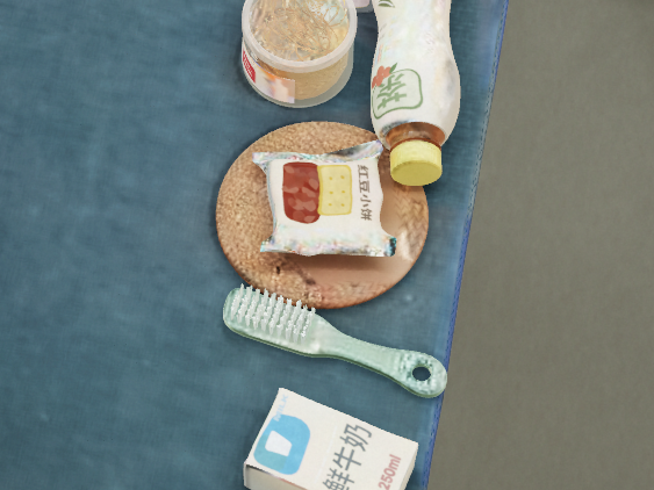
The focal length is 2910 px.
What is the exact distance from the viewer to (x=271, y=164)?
214.7 cm

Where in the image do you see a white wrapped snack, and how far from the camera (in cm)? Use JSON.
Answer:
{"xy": [343, 207], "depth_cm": 213.3}

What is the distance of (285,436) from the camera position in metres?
2.04

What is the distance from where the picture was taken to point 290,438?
203.6 cm

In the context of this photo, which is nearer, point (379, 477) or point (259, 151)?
point (379, 477)

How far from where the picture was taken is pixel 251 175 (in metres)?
2.17

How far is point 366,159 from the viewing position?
84.80 inches

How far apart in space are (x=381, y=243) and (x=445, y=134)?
103 millimetres

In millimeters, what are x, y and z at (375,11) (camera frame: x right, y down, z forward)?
(37, -178, 2215)

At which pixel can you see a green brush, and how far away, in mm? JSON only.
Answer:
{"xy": [309, 333], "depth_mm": 2114}

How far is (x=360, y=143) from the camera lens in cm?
219.0

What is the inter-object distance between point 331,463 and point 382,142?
270 mm

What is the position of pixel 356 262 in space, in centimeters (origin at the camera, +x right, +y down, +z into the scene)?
(2.1, 1.3, 214.2)

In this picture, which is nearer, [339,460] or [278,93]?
[339,460]

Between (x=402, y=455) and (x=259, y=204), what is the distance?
242mm

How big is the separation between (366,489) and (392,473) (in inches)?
0.86

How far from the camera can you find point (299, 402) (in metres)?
2.05

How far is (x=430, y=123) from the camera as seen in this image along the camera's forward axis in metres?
2.15

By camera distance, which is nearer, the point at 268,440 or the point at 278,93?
the point at 268,440

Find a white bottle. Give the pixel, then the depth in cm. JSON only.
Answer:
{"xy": [402, 13], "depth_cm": 218.6}
